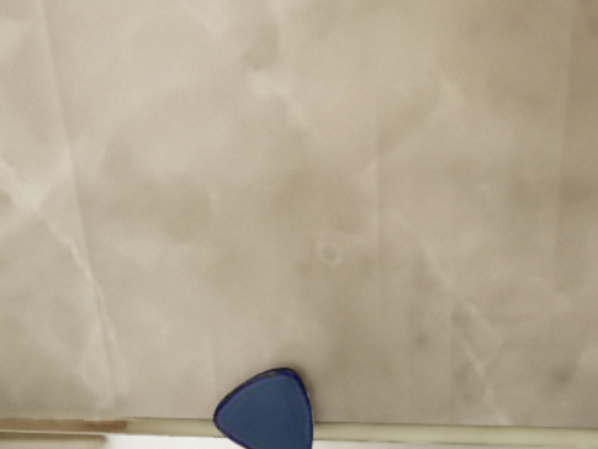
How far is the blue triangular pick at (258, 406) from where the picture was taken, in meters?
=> I'd estimate 0.156 m.
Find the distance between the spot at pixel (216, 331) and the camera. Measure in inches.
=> I'd estimate 6.1 in.
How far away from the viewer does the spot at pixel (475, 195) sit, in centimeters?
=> Estimated at 13.5 cm.
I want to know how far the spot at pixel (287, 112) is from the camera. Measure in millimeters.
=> It's about 136 mm away.
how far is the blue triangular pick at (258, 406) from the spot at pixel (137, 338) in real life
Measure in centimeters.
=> The distance is about 3.9 cm.
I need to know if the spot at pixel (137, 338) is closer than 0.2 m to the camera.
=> Yes.
